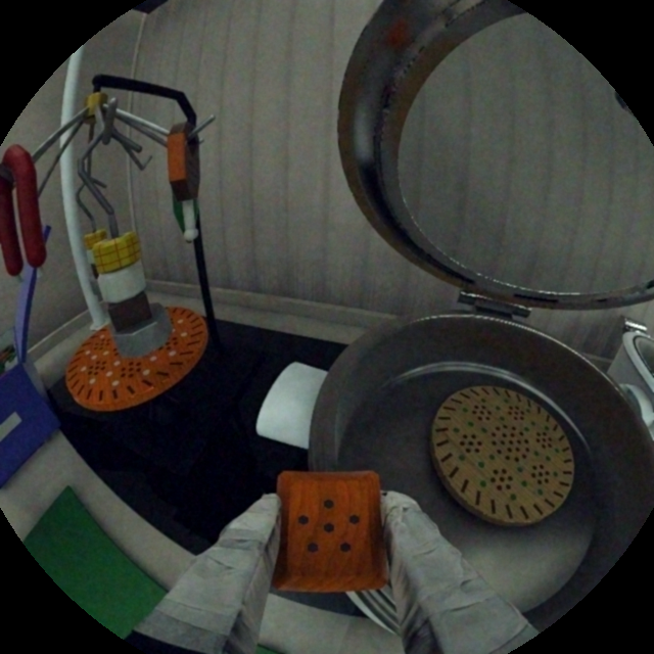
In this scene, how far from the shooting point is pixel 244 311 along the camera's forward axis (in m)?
0.50

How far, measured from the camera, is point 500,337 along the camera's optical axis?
0.26m

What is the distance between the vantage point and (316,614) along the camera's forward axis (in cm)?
10.2

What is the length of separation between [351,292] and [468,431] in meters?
0.33

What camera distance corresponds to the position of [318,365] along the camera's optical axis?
0.36 metres

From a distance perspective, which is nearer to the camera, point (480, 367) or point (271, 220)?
point (480, 367)

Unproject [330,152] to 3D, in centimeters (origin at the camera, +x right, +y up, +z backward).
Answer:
(0.6, 28.6, -35.6)

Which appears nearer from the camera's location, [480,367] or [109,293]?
[109,293]

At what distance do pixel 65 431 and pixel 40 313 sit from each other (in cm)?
39.0

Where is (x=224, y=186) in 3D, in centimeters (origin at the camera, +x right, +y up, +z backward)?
(-20.7, 28.3, -43.6)

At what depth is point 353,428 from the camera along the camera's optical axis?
0.712 feet

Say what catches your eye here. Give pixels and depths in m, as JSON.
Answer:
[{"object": "white octagonal ring", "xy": [133, 282], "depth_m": 0.111}, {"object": "orange-brown block", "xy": [322, 532], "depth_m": 0.059}, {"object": "tan round disc", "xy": [469, 451], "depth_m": 0.179}]

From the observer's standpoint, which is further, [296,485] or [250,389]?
[250,389]

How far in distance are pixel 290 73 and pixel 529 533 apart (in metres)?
0.67

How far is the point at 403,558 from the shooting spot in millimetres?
41

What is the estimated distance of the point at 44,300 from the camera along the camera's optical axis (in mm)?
337

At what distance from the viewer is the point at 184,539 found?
0.462 ft

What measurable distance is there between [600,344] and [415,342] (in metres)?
0.51
